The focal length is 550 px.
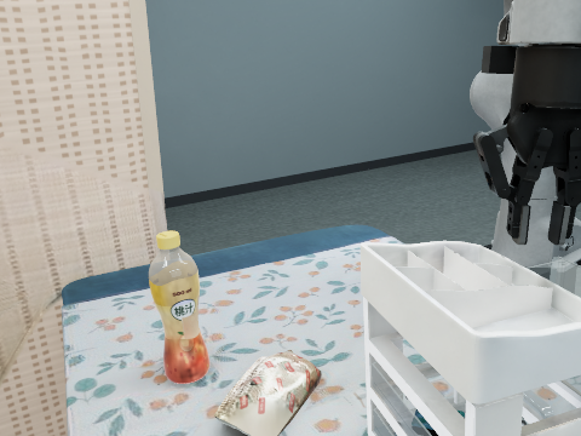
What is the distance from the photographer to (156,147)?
1.249 meters

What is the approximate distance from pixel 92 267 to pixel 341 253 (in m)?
0.552

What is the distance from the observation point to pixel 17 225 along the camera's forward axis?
45.27 inches

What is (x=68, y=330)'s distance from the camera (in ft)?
3.227

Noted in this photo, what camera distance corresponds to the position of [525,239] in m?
0.486

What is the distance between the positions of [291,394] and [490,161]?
0.415 m

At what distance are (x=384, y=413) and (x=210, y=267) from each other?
0.682 metres

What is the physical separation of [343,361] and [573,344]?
0.437 m

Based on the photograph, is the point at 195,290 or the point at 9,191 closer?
the point at 195,290

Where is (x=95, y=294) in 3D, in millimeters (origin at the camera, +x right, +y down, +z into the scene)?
(-388, 153, 1120)

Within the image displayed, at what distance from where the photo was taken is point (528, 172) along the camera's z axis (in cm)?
46.2

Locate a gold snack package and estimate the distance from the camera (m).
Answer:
(262, 391), 0.702 m

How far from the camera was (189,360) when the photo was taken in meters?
0.784

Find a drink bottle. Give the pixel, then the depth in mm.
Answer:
(168, 288), 744 mm

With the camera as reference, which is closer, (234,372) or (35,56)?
(234,372)

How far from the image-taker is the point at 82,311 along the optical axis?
3.436ft

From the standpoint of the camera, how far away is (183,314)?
764 millimetres

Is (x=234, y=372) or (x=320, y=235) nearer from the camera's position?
(x=234, y=372)

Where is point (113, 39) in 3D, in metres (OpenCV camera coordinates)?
(-0.366, -0.370, 1.162)
